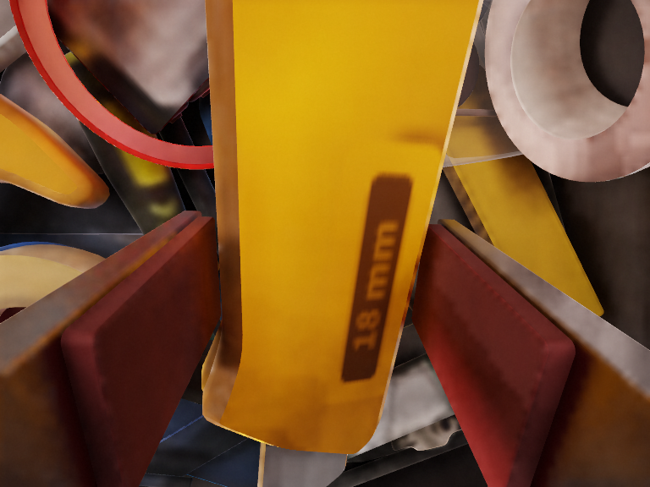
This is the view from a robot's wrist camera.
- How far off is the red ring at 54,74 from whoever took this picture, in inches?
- 3.1 inches
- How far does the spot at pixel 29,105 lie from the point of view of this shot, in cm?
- 12.3 centimeters
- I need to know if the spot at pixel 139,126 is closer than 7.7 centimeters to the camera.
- nope
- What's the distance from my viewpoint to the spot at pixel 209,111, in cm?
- 12.5 centimeters
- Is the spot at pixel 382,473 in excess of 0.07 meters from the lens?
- yep
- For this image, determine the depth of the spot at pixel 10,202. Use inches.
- 5.4 inches
